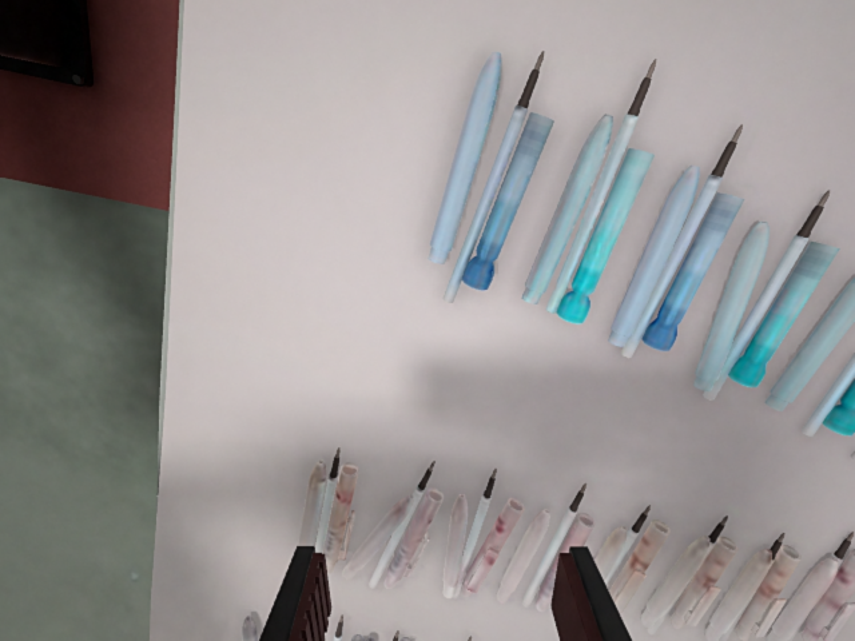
Looking at the wrist camera feed, what's the up/down separation between the pen refill near 579,246 and the gripper's pointing line? 6.6cm up
Is the pen refill near 579,246 beyond where the jaws end up after a 23cm advance along their pointing direction? Answer yes or no. no
What's the along-axis gap between the gripper tips and the surface at 770,273? 11.3cm
How much approach distance remains between the fingertips and the surface at 462,522? 10.4cm
Can you confirm the jaws are lined up with the surface at 462,522 to within 5cm? Answer yes or no. no
